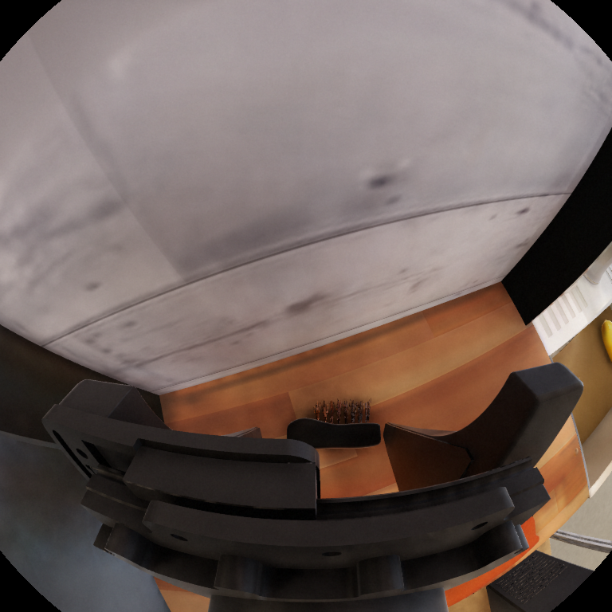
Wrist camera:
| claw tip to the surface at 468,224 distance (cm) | 14.0 |
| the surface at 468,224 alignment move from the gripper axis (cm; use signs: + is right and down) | 7.2, -11.9 |
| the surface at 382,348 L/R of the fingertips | right |
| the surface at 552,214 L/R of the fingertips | right |
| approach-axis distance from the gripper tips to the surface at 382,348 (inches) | 2.7 |
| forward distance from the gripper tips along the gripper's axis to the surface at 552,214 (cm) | 4.4 |
